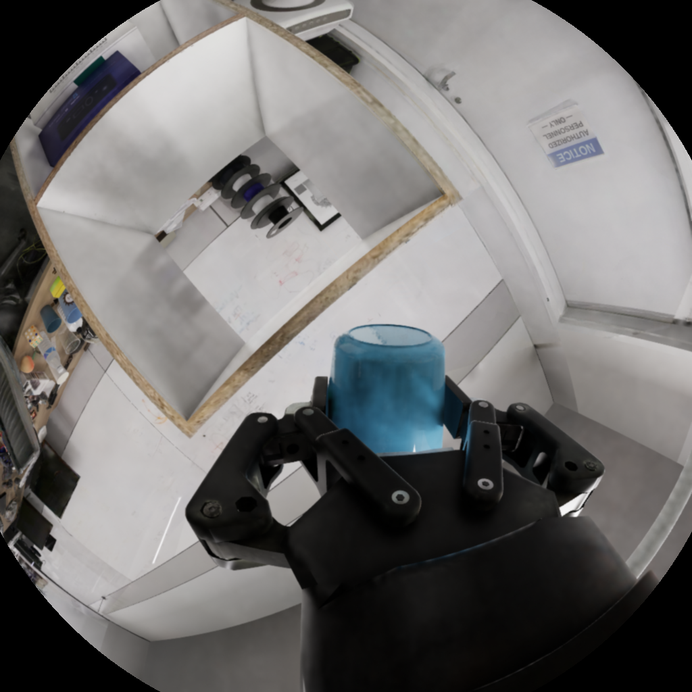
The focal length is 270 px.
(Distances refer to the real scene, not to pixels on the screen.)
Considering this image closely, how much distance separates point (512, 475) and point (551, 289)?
5.366 ft

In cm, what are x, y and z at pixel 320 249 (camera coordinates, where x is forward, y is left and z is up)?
(125.6, 12.3, 47.2)

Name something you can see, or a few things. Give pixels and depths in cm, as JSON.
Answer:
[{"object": "white shelf cabinet", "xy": [169, 326], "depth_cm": 26.9}, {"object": "filament spool", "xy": [244, 194], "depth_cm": 92.5}]

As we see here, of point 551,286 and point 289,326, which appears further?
point 551,286

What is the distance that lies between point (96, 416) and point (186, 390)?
172.3 centimetres

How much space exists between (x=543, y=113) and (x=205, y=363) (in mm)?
1367

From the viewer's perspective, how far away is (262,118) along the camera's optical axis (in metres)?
0.328

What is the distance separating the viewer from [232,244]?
1.163 metres

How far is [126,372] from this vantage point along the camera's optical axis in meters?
0.175

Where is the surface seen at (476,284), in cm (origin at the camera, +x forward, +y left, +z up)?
(146.5, -77.9, 37.0)

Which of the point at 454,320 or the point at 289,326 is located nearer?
the point at 289,326

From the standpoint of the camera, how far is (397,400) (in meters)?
0.113

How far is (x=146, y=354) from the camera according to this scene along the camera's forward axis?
201 mm

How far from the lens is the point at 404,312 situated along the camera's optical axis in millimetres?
1405

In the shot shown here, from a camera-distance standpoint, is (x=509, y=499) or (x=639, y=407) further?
(x=639, y=407)

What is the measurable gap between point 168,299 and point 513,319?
187.1 cm

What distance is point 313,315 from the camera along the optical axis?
0.194 metres

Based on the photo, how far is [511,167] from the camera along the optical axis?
95.2cm
